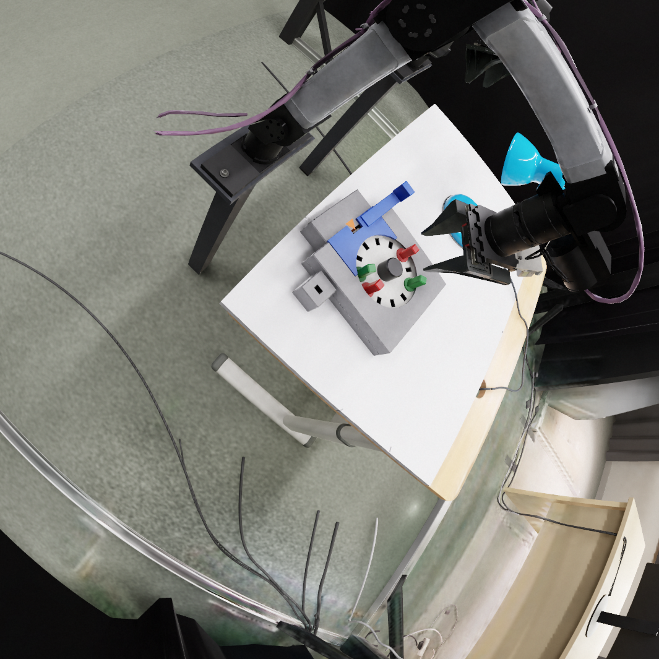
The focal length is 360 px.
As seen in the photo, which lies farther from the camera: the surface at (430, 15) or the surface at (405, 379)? The surface at (405, 379)
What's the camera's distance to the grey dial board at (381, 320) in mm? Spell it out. Five hundred sixty-nine millimetres
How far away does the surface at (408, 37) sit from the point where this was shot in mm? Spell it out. Two hundred fifty-four millimetres
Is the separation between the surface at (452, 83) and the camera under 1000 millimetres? No
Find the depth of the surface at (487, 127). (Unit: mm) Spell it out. One thousand four hundred forty-seven millimetres
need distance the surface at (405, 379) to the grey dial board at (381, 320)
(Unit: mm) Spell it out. One hundred thirty-three millimetres
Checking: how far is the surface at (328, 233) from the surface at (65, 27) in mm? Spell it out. One thousand seven hundred fifty-seven millimetres
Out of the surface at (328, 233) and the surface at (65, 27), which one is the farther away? The surface at (65, 27)
